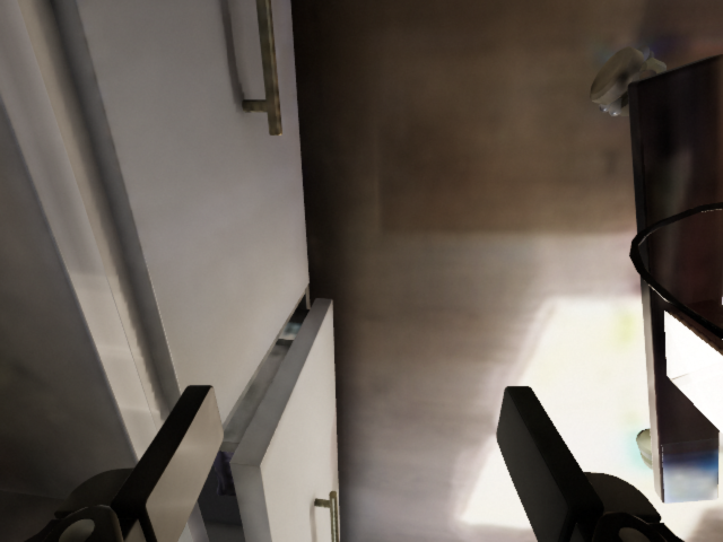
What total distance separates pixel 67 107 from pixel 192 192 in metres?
0.071

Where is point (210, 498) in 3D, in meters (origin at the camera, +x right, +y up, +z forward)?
(-0.275, -0.415, 0.658)

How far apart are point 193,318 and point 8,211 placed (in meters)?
0.100

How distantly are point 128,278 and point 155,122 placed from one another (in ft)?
0.248

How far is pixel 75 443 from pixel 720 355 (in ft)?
1.746

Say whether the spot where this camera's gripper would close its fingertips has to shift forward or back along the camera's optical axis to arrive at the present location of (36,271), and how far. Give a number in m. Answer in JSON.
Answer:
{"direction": "forward", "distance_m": 0.019}

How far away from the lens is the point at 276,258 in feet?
1.124

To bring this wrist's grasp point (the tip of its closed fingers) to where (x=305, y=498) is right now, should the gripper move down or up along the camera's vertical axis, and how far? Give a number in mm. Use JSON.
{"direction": "down", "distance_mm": 209}

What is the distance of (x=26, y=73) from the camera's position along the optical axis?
122mm

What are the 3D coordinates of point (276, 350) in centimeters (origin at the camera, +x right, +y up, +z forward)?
(-9.2, -8.6, 39.2)

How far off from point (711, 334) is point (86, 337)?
53.6 centimetres

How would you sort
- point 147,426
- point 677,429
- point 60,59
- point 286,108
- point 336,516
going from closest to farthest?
point 60,59
point 147,426
point 286,108
point 336,516
point 677,429

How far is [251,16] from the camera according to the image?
26.5 cm

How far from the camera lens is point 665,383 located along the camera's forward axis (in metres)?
0.481

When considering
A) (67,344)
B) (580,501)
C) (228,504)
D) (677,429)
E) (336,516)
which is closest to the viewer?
(580,501)

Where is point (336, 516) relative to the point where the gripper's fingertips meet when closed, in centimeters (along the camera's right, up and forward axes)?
(-3.0, -26.0, 31.6)

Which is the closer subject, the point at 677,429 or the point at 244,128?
the point at 244,128

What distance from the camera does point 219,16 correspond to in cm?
22.3

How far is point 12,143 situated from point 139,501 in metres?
0.124

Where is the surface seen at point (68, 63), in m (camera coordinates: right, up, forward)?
(-0.112, 0.079, 0.138)

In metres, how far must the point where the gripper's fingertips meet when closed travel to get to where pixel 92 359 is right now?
0.122

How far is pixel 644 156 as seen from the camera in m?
0.380

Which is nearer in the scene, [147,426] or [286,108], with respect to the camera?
[147,426]

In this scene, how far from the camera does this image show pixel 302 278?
0.432 metres

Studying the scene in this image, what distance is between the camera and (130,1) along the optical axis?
15.4cm

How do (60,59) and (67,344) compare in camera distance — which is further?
(67,344)

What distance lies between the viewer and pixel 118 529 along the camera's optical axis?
0.218 ft
